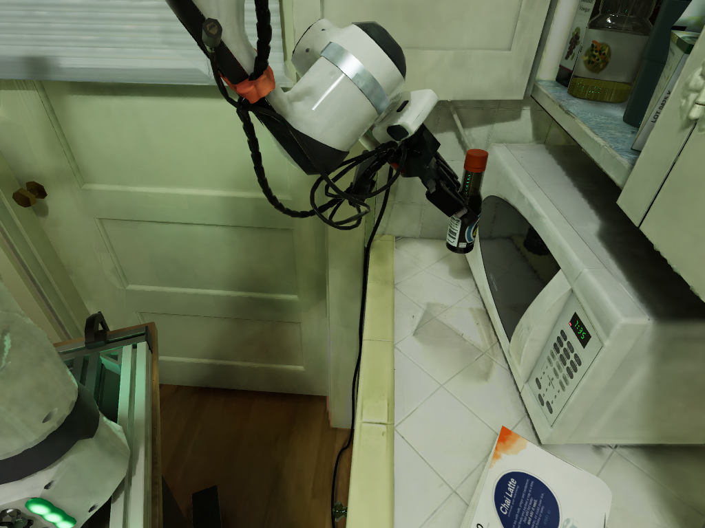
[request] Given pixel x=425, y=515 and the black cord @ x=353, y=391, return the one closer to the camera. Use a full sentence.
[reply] Comparing pixel x=425, y=515 with the black cord @ x=353, y=391, the nearer to the camera is pixel x=425, y=515.
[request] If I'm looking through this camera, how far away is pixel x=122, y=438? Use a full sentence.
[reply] Pixel x=122, y=438 sits 524 mm from the camera.
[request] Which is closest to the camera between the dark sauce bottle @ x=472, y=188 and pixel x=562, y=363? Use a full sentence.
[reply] Of the dark sauce bottle @ x=472, y=188 and pixel x=562, y=363, nearest the camera position is pixel x=562, y=363.
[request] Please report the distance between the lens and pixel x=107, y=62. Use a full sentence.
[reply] Relative to the camera, pixel x=107, y=62 sits at a depth of 850 mm.
